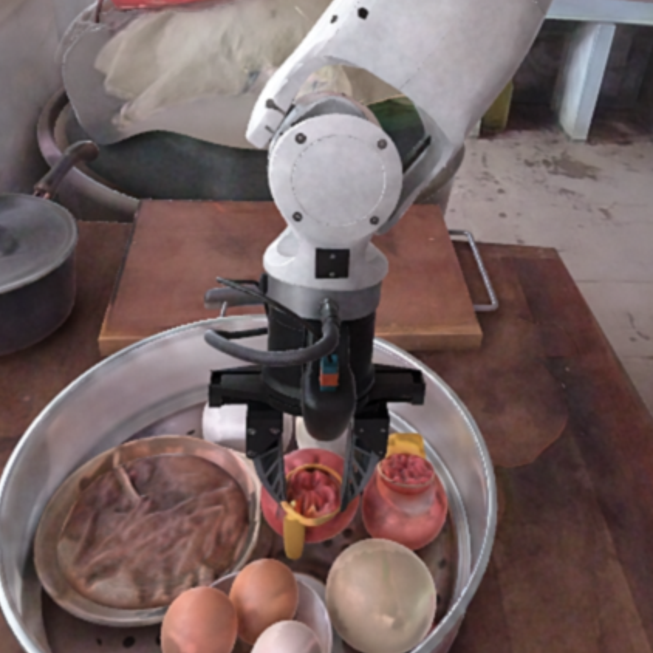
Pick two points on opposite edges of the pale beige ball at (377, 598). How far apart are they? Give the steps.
True size ≈ 7.9 cm
Endpoints: (325, 598), (436, 598)
Size in pixels = 436 - 325 = 111 px
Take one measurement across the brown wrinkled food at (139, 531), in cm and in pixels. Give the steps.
True size ≈ 13.7 cm
Endpoints: (62, 531), (247, 531)
Size in pixels = 247 - 62 = 185 px
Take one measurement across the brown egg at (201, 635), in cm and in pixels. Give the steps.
True size ≈ 4.8 cm
Endpoints: (164, 617), (231, 650)
Size in pixels = √((231 - 164)² + (650 - 617)²) = 75 px
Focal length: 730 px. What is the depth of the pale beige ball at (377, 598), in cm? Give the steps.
Depth = focal length · true size / size in pixels = 730 · 7.9 / 111 = 52.0 cm
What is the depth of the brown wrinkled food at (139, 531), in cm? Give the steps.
Depth = focal length · true size / size in pixels = 730 · 13.7 / 185 = 54.1 cm
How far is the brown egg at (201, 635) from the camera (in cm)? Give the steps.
Depth = focal length · true size / size in pixels = 730 · 4.8 / 75 = 46.7 cm
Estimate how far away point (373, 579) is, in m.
0.510
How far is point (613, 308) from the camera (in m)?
2.242
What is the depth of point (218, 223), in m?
0.918
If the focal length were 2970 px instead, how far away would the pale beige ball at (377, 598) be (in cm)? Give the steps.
Depth = focal length · true size / size in pixels = 2970 · 7.9 / 111 = 211.4 cm
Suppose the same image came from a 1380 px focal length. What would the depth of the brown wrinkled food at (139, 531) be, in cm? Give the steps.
Depth = focal length · true size / size in pixels = 1380 · 13.7 / 185 = 102.2 cm
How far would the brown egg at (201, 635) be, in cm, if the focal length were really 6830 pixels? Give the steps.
Depth = focal length · true size / size in pixels = 6830 · 4.8 / 75 = 437.1 cm
